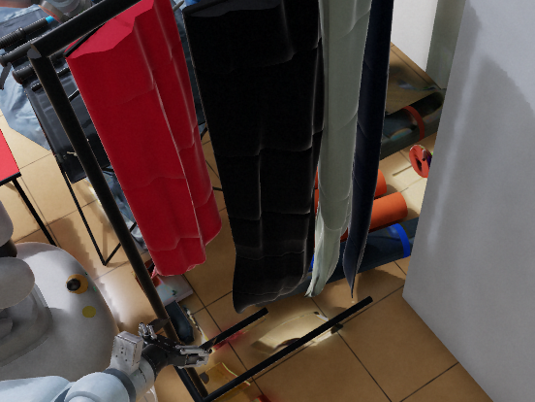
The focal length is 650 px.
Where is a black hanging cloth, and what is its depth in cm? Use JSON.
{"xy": [266, 80], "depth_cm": 114.8}
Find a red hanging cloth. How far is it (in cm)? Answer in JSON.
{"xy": [180, 222], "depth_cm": 142.5}
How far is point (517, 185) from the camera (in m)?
1.28
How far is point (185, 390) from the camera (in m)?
1.96
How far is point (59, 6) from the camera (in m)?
1.57
